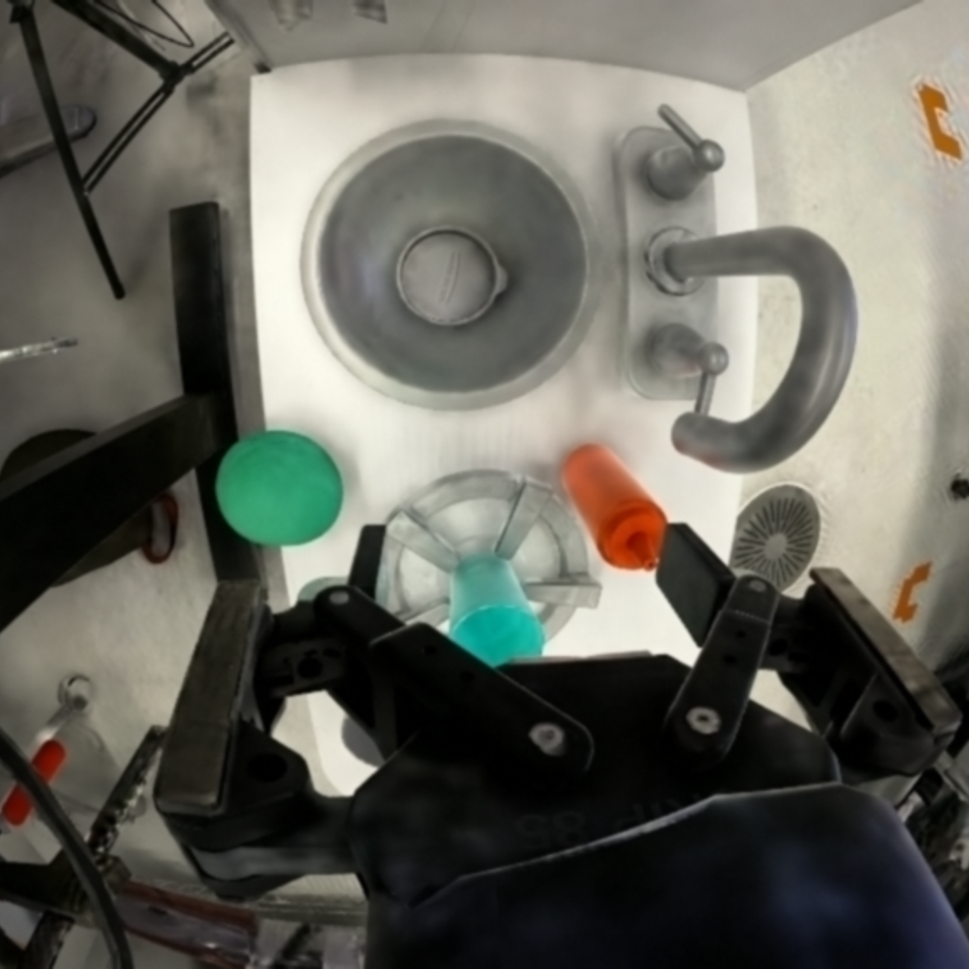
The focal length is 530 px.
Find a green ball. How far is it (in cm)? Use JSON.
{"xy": [259, 481], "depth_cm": 24.9}
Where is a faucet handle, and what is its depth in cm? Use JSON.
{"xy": [683, 342], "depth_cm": 23.8}
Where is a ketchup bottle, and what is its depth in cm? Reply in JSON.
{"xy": [601, 471], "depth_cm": 25.8}
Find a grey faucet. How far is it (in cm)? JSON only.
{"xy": [779, 248], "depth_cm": 14.6}
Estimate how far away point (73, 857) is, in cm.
6.5
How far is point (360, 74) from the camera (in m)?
0.234
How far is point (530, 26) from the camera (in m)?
0.194
